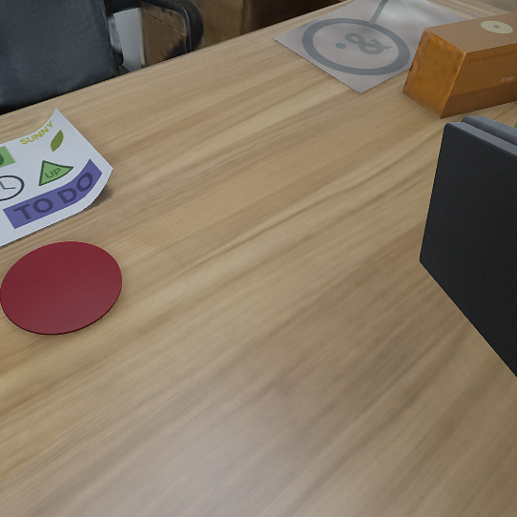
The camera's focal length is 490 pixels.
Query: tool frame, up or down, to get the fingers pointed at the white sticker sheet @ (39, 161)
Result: down
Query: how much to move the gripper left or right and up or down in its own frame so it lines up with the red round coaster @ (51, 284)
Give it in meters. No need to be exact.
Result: left by 0.11 meters, down by 0.15 meters
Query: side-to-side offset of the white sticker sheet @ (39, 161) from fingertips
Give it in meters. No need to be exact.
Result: left by 0.16 meters
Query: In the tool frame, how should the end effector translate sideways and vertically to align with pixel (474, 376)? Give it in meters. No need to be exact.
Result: right by 0.18 meters, down by 0.19 meters
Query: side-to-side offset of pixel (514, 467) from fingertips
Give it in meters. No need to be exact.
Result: right by 0.18 meters
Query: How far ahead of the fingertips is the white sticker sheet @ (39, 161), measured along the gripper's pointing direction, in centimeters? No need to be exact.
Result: 37 centimeters
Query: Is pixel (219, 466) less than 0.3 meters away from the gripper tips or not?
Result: yes
